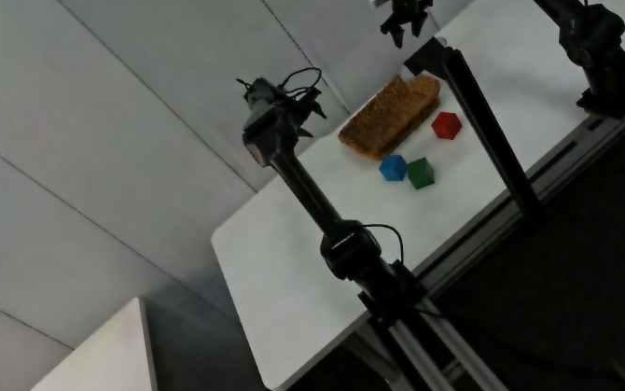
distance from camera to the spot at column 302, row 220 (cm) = 150
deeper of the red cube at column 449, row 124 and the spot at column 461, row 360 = red cube at column 449, row 124
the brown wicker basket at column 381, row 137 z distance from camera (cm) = 150
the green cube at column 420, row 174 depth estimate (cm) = 126
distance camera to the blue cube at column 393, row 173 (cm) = 134
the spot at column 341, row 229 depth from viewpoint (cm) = 96
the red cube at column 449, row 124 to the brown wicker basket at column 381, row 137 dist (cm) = 23
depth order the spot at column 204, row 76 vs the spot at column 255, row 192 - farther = spot at column 255, row 192
